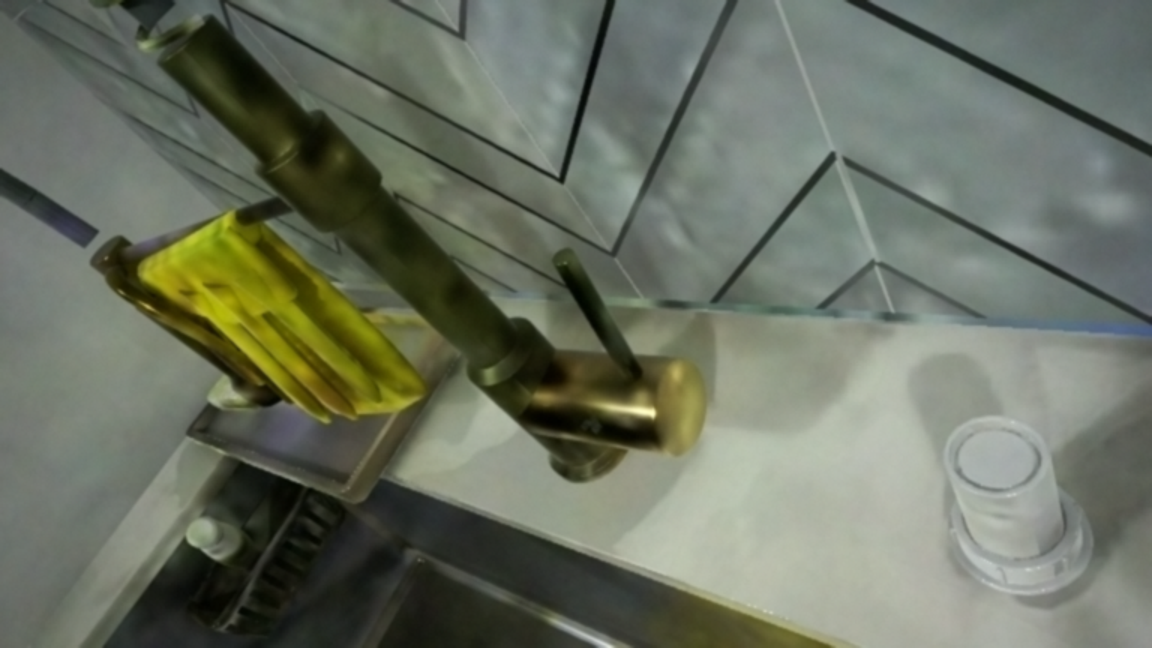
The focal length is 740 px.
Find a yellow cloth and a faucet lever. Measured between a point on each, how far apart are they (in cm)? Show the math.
Yellow cloth: at (261, 285), depth: about 33.2 cm
Faucet lever: at (575, 275), depth: about 27.0 cm
Gap in the image plane: about 14.1 cm
Depth gap = 33.2 - 27.0 = 6.2 cm
Distance = sqrt(gap in the image plane^2 + depth gap^2) = sqrt(14.1^2 + 6.2^2) = 15.4 cm
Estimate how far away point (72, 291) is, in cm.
58.7
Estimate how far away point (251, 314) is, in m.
0.358
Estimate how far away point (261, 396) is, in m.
0.470
